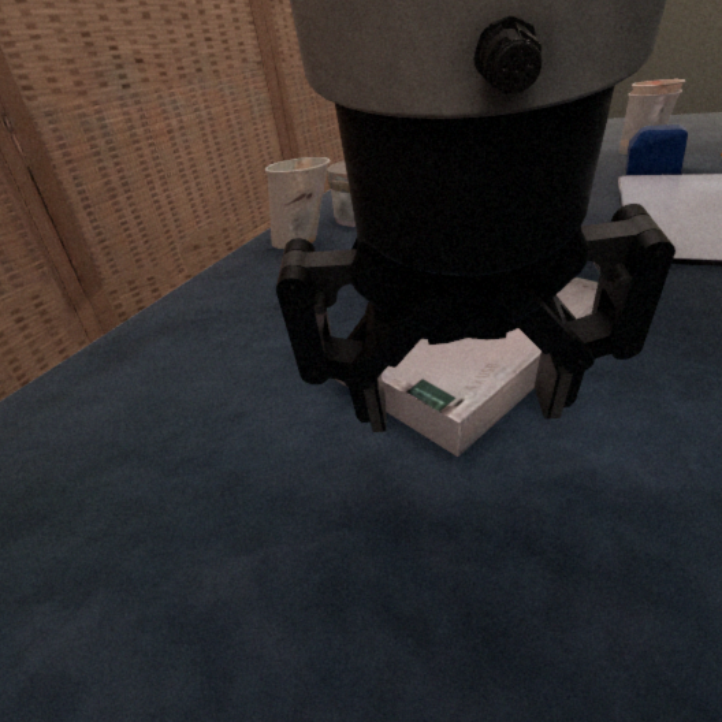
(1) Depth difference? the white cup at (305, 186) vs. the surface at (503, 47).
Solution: About 42.4 centimetres.
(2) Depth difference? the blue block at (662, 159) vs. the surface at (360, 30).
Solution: About 50.5 centimetres.
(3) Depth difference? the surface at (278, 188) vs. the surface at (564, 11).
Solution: About 42.4 centimetres.
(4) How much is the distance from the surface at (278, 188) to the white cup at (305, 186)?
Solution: About 3.0 centimetres.
